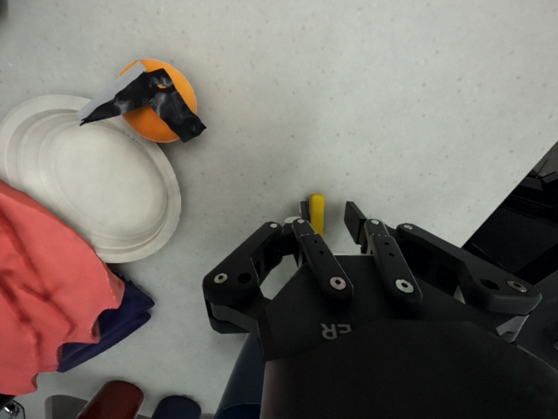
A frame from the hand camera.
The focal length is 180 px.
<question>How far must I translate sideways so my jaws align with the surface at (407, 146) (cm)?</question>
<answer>Best guess: 6.8 cm to the right.</answer>
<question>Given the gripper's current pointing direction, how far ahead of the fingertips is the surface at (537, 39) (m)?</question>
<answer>0.013 m along the approach axis.</answer>
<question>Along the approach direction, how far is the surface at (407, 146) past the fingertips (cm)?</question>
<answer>Around 1.2 cm to go.</answer>
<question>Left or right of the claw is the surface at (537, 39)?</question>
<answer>Easy: right.</answer>
